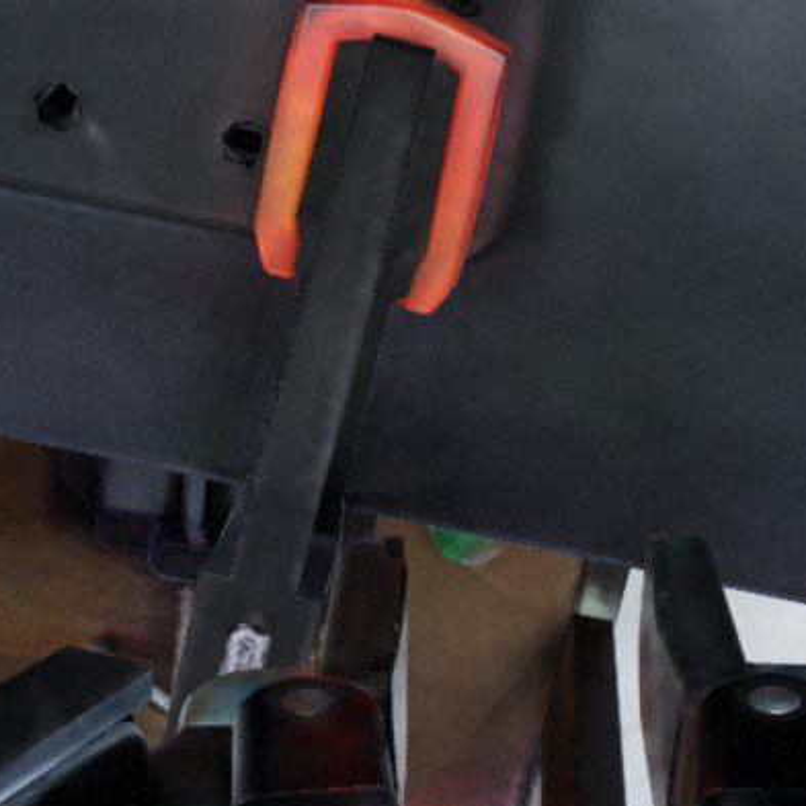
**Should you shift left or right to be lined up with pixel (156, 427)?**
left

**From the tips of the fingers, how far forward along the approach axis is pixel (156, 427)? Measure in inches. A rough figure will do.**
3 inches

